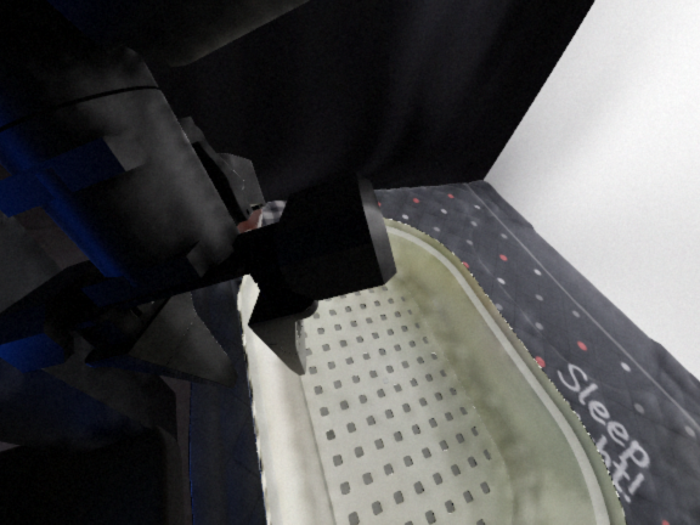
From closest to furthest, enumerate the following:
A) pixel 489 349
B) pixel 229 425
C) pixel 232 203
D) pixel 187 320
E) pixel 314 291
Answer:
pixel 314 291, pixel 232 203, pixel 187 320, pixel 229 425, pixel 489 349

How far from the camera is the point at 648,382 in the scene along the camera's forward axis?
0.32m

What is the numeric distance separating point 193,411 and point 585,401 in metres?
0.35

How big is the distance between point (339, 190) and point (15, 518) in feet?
2.79

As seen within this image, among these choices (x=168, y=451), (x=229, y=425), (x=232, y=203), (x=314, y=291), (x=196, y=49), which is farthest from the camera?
(x=168, y=451)

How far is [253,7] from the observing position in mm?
65

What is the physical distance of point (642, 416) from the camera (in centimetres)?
29.3

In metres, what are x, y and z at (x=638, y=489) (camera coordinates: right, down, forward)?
(0.230, 0.183, 0.247)

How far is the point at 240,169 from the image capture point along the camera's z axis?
0.16 m

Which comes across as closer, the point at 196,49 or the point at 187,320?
the point at 196,49

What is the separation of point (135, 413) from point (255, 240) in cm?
62.3

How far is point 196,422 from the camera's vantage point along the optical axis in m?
0.19

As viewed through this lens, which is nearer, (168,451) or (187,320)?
(187,320)

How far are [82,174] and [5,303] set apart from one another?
0.32 m

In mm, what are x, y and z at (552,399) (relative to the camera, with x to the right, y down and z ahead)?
(152, 104, 227)

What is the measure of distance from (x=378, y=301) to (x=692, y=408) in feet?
1.09

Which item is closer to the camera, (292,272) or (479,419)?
(292,272)

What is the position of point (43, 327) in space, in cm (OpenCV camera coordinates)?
(-13.1, 2.8, 10.8)

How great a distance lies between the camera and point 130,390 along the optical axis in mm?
506

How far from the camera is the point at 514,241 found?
0.43 meters

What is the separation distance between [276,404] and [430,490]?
122 mm

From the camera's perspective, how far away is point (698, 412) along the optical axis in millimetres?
311

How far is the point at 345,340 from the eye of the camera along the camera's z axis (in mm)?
254
